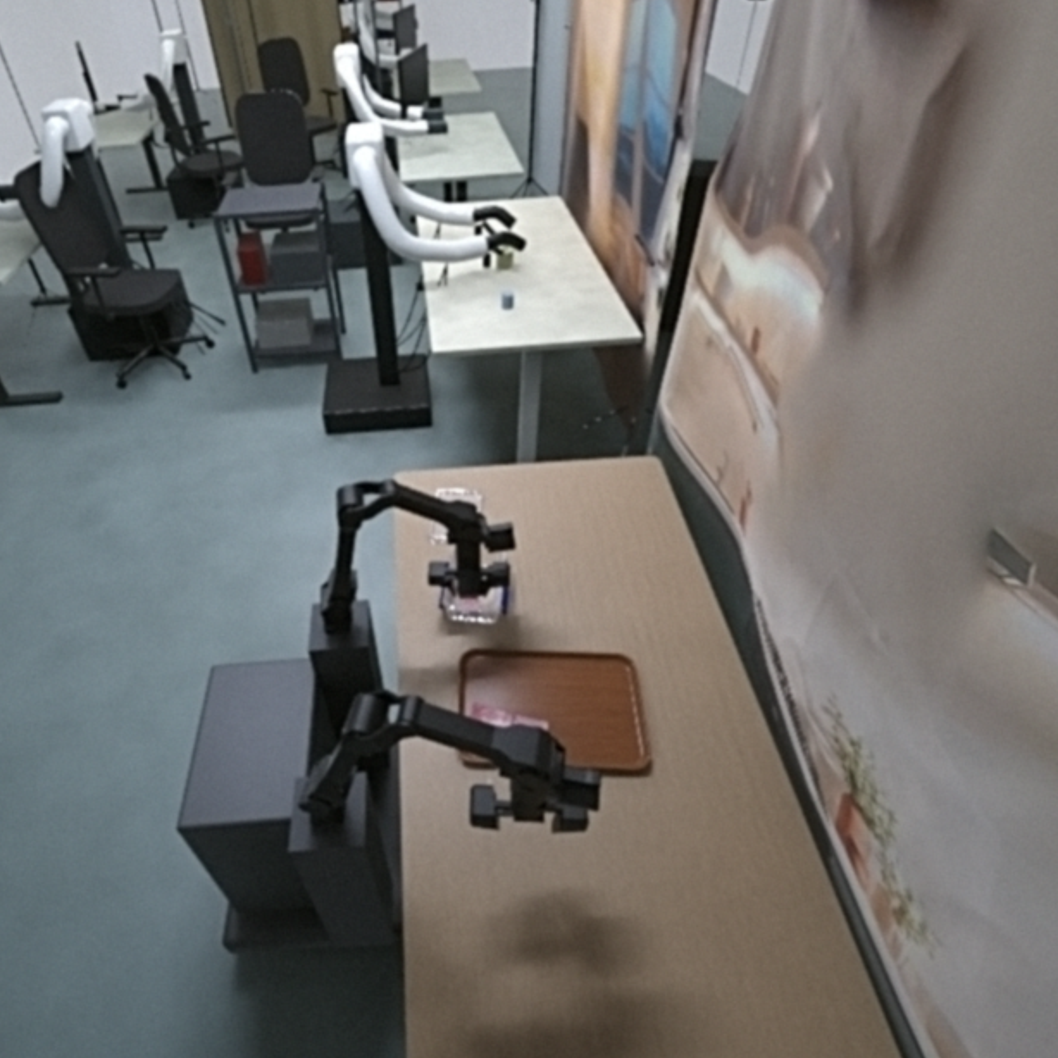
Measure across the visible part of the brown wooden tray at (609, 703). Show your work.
True size ≈ 38.8 cm
Opposite edges: (456, 705), (644, 712)
Apparent size = √((644 − 456)² + (712 − 705)²) = 188 px
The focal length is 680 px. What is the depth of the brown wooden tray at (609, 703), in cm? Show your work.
Depth = focal length × true size / apparent size = 680 × 38.8 / 188 = 140.3 cm
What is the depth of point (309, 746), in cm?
148.8
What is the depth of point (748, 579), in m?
1.593
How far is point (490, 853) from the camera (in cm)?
121.8
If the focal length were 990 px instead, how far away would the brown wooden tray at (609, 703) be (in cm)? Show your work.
Depth = focal length × true size / apparent size = 990 × 38.8 / 188 = 204.3 cm
